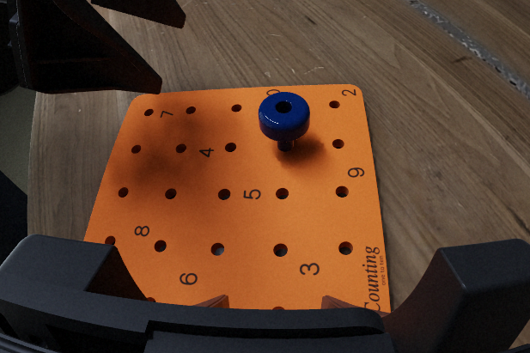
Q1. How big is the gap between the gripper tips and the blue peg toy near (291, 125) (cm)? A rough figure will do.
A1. approx. 11 cm

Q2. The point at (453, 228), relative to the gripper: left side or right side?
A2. right

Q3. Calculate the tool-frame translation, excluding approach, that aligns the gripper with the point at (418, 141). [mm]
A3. right 111 mm, up 24 mm

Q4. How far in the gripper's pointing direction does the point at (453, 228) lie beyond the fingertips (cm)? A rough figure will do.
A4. approx. 6 cm

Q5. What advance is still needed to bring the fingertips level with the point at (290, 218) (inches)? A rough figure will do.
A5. approx. 3 in

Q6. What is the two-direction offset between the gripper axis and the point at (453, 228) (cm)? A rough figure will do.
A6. right 12 cm, down 1 cm

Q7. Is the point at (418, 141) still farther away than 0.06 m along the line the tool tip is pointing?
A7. yes

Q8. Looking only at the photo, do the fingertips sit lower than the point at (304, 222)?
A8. yes

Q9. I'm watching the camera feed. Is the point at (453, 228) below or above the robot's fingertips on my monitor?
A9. above

